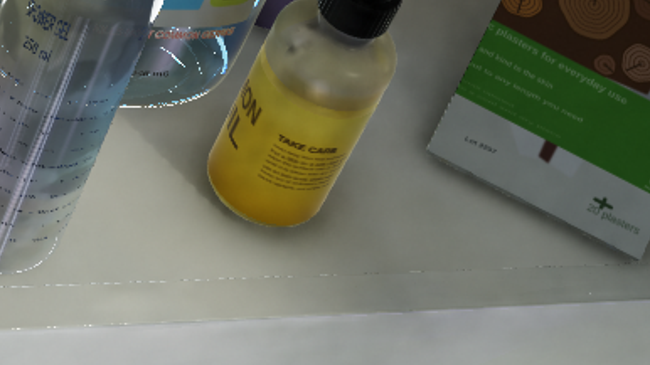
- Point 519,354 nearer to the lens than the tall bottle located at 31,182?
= nope
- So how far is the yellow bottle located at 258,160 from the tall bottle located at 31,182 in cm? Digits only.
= 10.5
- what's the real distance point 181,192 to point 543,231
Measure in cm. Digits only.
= 15.4
